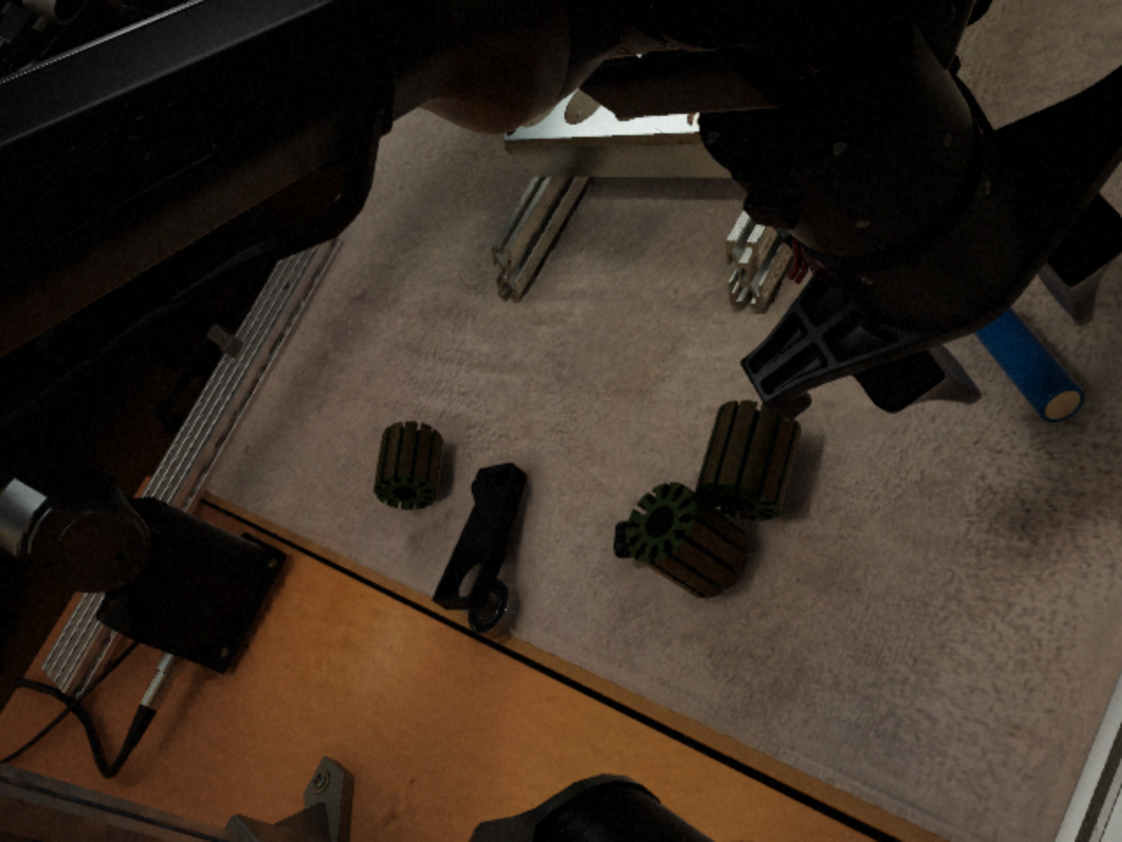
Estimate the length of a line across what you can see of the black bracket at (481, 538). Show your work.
Actual span ≈ 9.3 cm
Opposite edges: (457, 610), (508, 463)
Apparent span = √((508 − 457)² + (610 − 463)²) = 156 px
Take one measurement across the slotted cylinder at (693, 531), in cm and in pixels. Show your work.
Actual span ≈ 3.9 cm
Opposite edges: (663, 577), (711, 505)
Apparent span = √((711 − 663)² + (577 − 505)²) = 87 px
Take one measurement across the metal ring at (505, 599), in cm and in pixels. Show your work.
Actual span ≈ 3.3 cm
Opposite edges: (476, 634), (517, 588)
Apparent span = √((517 − 476)² + (634 − 588)²) = 62 px
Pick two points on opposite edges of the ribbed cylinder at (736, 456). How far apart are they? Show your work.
Actual span ≈ 3.9 cm
Opposite edges: (706, 448), (790, 472)
Apparent span = √((790 − 706)² + (472 − 448)²) = 87 px
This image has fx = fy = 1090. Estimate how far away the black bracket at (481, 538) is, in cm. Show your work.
Depth = focal length × actual span / apparent span = 1090 × 9.3 / 156 = 65.0 cm
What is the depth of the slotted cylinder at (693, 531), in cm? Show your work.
Depth = focal length × actual span / apparent span = 1090 × 3.9 / 87 = 48.9 cm
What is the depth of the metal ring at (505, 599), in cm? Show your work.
Depth = focal length × actual span / apparent span = 1090 × 3.3 / 62 = 58.0 cm
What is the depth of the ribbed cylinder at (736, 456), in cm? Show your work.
Depth = focal length × actual span / apparent span = 1090 × 3.9 / 87 = 48.9 cm
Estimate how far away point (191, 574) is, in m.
0.750
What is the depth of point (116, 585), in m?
0.713
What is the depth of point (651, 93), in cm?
24.7
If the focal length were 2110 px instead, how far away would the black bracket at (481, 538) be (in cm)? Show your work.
Depth = focal length × actual span / apparent span = 2110 × 9.3 / 156 = 125.8 cm
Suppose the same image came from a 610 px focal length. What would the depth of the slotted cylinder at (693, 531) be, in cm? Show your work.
Depth = focal length × actual span / apparent span = 610 × 3.9 / 87 = 27.3 cm
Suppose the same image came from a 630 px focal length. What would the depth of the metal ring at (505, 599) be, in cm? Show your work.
Depth = focal length × actual span / apparent span = 630 × 3.3 / 62 = 33.5 cm
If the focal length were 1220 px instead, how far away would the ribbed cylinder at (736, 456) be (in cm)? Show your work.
Depth = focal length × actual span / apparent span = 1220 × 3.9 / 87 = 54.7 cm
